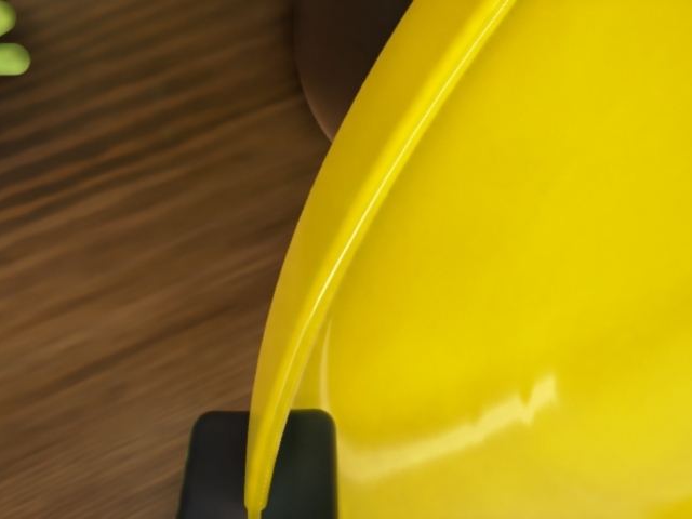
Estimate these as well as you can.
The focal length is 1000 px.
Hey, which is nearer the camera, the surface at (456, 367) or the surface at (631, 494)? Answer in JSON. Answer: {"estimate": "surface at (456, 367)"}
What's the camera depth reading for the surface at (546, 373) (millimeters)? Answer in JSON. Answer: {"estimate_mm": 122}
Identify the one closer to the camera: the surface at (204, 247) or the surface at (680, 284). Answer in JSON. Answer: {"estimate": "surface at (680, 284)"}
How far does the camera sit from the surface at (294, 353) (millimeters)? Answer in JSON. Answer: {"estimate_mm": 75}
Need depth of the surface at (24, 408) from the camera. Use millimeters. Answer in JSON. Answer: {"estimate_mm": 206}
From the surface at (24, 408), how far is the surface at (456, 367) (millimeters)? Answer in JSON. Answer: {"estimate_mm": 122}
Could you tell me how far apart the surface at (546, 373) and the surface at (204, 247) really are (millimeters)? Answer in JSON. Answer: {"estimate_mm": 96}
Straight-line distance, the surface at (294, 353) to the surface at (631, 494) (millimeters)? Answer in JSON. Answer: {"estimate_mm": 95}
